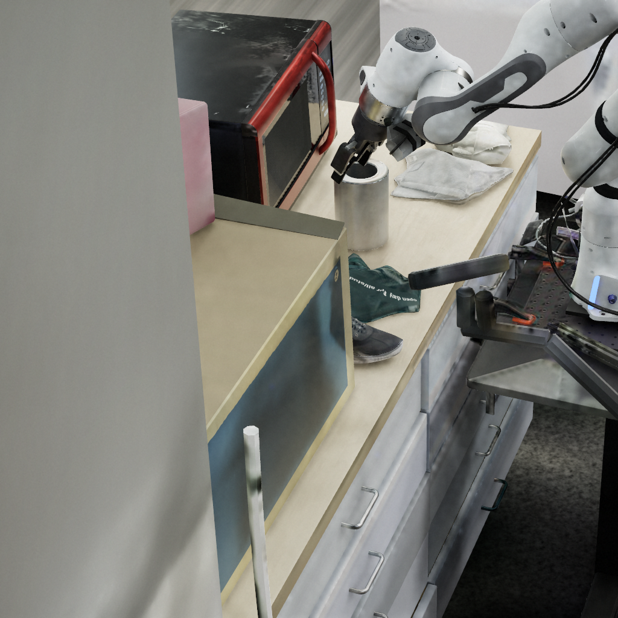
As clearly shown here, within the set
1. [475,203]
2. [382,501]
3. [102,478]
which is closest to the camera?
[102,478]

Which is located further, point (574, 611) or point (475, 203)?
point (574, 611)

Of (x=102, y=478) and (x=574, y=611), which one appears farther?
(x=574, y=611)

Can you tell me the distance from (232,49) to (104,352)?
1.702 m

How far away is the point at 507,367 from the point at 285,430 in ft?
2.261

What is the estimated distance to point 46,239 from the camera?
181.5 cm

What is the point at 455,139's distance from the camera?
3106 millimetres

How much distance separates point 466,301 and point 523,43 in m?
0.473

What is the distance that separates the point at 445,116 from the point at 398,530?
78.0 centimetres

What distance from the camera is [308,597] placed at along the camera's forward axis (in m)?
2.884

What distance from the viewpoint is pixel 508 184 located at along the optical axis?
12.080ft

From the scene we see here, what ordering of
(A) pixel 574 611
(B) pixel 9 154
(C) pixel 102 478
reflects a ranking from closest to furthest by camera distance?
(B) pixel 9 154 < (C) pixel 102 478 < (A) pixel 574 611

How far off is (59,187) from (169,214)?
302 millimetres

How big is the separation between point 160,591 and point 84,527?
0.292 metres

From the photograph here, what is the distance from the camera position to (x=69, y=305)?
74.49 inches

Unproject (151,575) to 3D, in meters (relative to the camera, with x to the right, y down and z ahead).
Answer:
(-0.199, 0.336, 2.250)

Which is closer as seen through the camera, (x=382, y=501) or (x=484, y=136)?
(x=382, y=501)

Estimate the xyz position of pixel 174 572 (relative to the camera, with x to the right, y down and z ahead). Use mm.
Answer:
(-176, 344, 2326)

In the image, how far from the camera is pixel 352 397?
308.4 centimetres

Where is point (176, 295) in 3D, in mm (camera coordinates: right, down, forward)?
(-162, -17, 2174)

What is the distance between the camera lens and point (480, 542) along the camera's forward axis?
4.060 metres

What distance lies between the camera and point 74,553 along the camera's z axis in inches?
79.27

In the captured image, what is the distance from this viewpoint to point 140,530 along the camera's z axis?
86.29 inches
